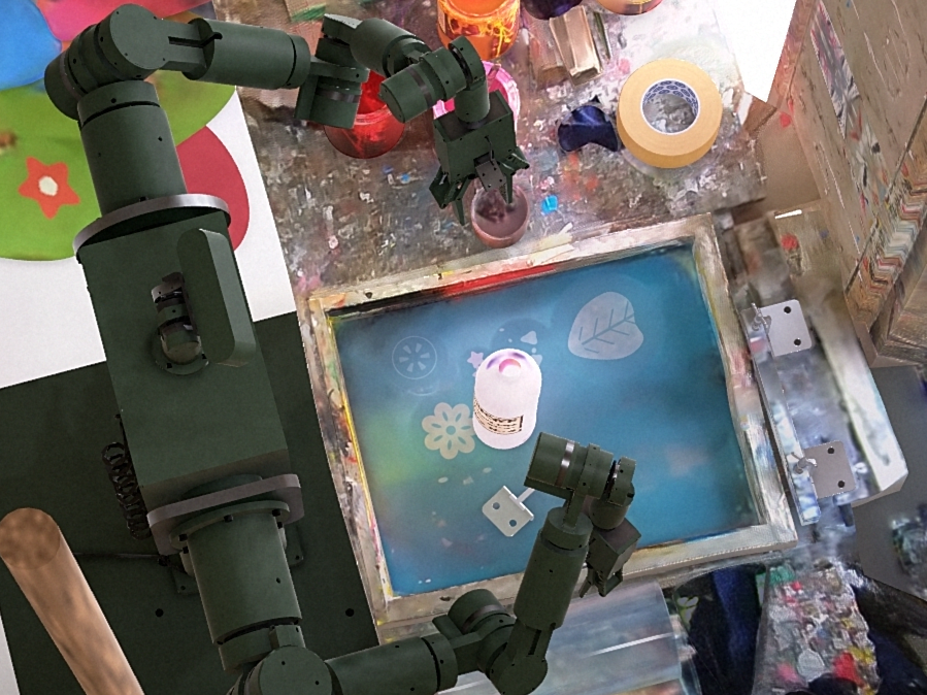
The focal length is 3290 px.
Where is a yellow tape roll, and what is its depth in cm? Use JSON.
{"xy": [692, 141], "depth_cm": 437.9}
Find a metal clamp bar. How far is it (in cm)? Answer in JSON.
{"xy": [767, 391], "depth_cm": 429.1}
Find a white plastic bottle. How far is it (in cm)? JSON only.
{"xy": [495, 403], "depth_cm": 412.2}
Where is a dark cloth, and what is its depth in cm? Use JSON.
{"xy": [722, 629], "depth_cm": 424.1}
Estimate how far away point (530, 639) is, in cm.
389.1
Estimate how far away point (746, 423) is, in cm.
429.1
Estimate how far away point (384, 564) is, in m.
4.246
